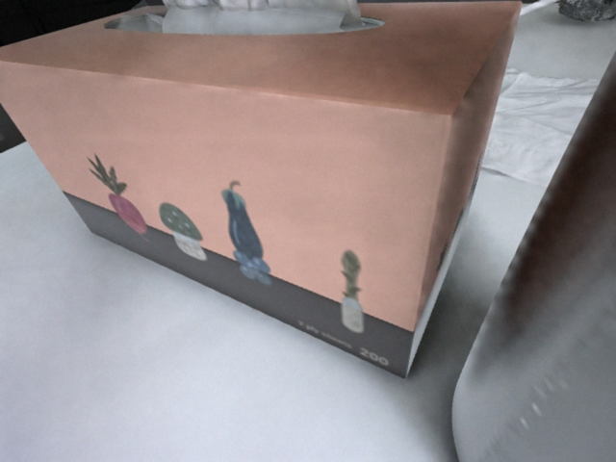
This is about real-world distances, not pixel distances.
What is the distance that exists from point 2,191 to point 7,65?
0.699 feet

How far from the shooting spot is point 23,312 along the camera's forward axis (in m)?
0.205

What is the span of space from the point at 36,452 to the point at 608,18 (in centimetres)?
77.5

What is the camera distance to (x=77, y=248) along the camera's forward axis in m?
0.243

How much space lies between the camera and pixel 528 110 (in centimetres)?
32.6

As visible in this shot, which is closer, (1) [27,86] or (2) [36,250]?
(1) [27,86]

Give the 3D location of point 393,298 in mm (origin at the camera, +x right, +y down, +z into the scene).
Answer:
(30, 24, 121)

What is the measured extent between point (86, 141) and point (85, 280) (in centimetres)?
9.6

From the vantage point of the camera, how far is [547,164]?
0.838ft

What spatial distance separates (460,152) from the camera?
0.101 m

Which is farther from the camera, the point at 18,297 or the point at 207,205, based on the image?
the point at 18,297

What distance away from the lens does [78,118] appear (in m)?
0.157

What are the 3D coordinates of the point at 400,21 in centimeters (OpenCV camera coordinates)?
(3.3, -7.4, 12.3)

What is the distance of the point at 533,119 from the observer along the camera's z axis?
11.85 inches

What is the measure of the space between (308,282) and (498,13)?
0.124 meters

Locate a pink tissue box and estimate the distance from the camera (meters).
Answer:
(298, 175), 0.107 meters

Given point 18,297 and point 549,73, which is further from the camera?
point 549,73

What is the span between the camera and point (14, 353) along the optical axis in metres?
0.184
